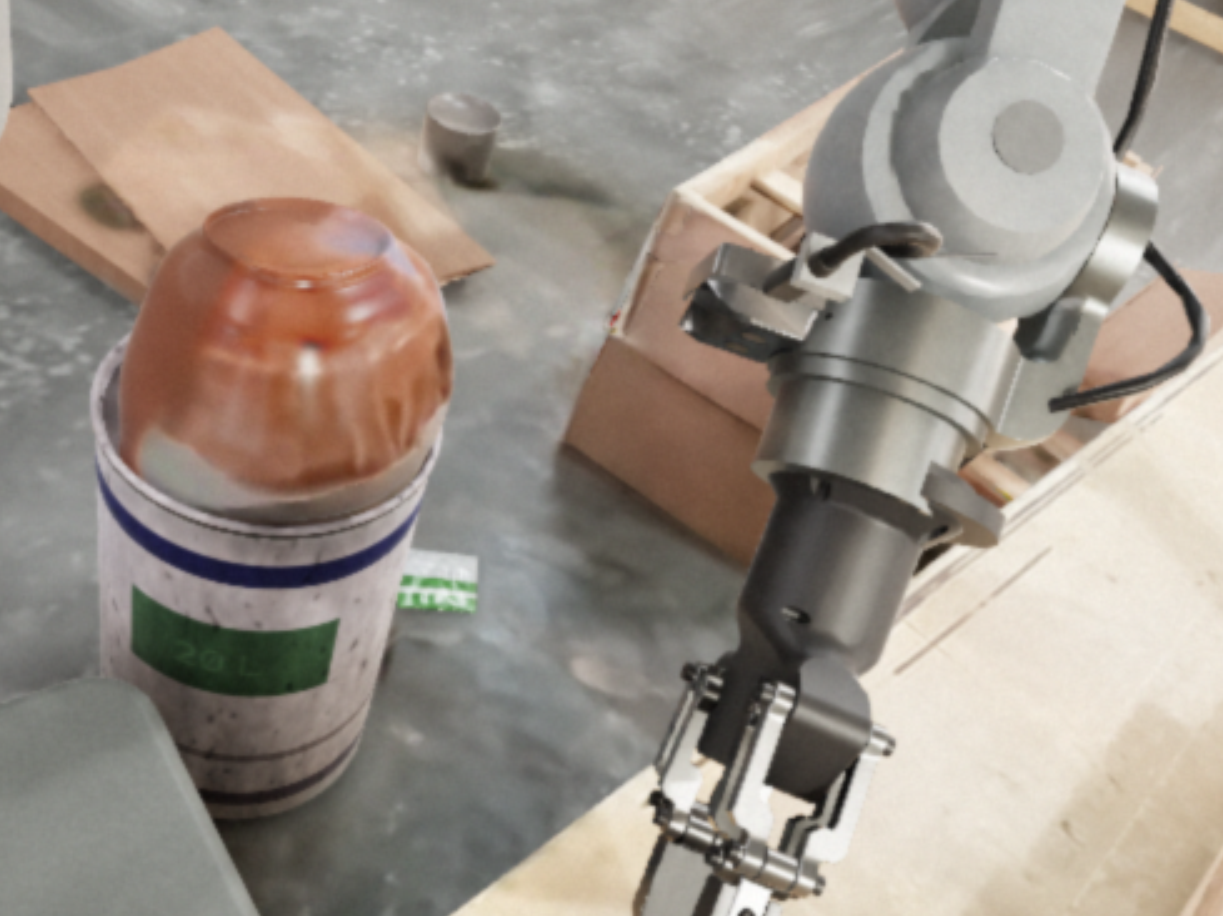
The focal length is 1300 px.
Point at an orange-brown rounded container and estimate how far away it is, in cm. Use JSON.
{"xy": [231, 356], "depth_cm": 98.9}
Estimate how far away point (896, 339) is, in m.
0.39
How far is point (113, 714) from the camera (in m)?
1.14
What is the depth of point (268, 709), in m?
1.24
